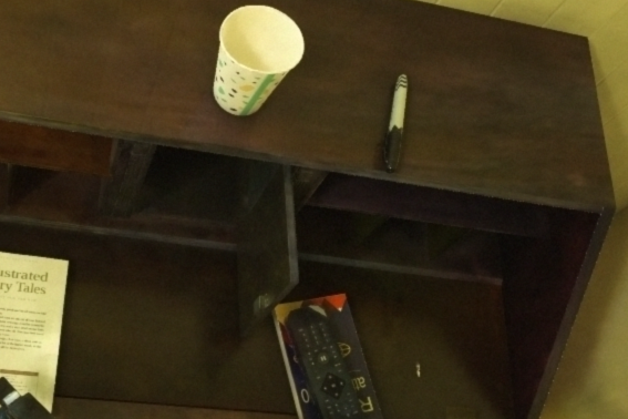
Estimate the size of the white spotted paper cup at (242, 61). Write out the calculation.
Physical size ≈ 12.2 cm
Endpoints: (214, 95), (284, 14)
Size in pixels = sqrt((284 - 214)^2 + (95 - 14)^2) = 107 px
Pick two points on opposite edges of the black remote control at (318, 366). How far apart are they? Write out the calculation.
Physical size ≈ 5.8 cm
Endpoints: (301, 373), (343, 358)
Size in pixels = sqrt((343 - 301)^2 + (373 - 358)^2) = 45 px
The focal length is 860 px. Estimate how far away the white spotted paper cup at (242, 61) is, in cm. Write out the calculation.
Depth = focal length * physical size / size in pixels = 860 * 12.2 / 107 = 98.1 cm
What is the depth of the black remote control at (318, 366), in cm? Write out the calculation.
Depth = focal length * physical size / size in pixels = 860 * 5.8 / 45 = 110.8 cm
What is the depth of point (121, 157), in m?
1.00
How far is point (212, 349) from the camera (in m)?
1.13
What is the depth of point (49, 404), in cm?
101.7
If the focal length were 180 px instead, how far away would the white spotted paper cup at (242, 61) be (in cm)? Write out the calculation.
Depth = focal length * physical size / size in pixels = 180 * 12.2 / 107 = 20.5 cm
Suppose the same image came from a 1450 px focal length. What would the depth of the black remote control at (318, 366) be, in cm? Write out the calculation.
Depth = focal length * physical size / size in pixels = 1450 * 5.8 / 45 = 186.9 cm
